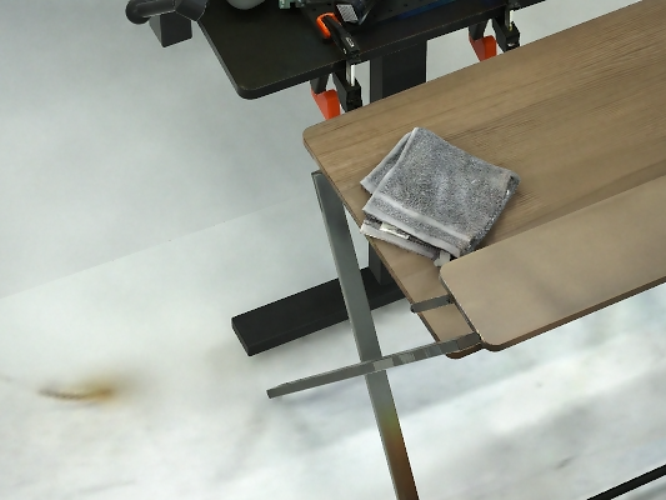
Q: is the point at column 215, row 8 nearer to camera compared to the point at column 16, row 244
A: yes
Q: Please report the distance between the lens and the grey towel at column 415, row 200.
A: 12.2 feet
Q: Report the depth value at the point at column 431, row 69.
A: 16.0 feet
